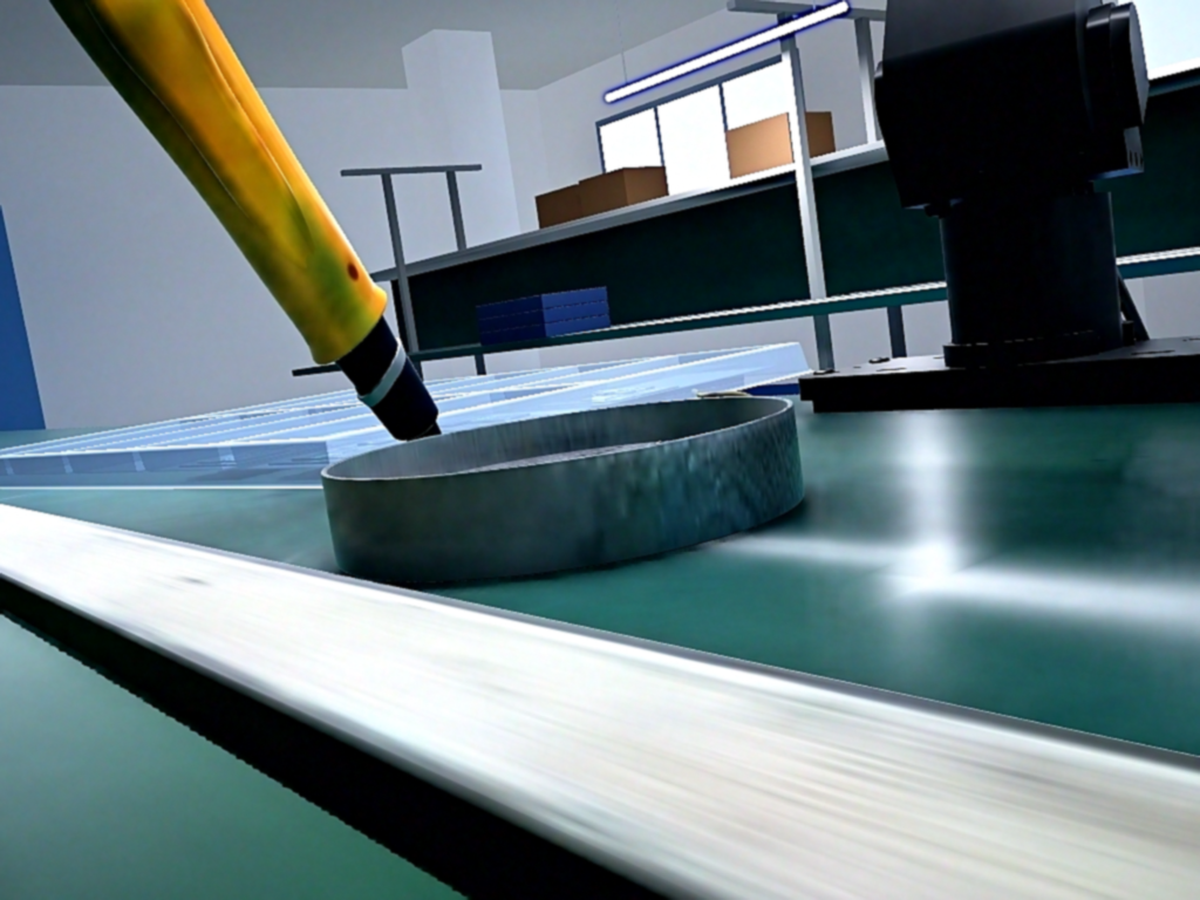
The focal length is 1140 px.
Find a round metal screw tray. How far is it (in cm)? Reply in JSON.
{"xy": [464, 489], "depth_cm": 25.4}
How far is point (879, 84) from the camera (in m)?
0.427
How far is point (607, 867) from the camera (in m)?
0.105
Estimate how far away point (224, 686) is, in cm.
18.6
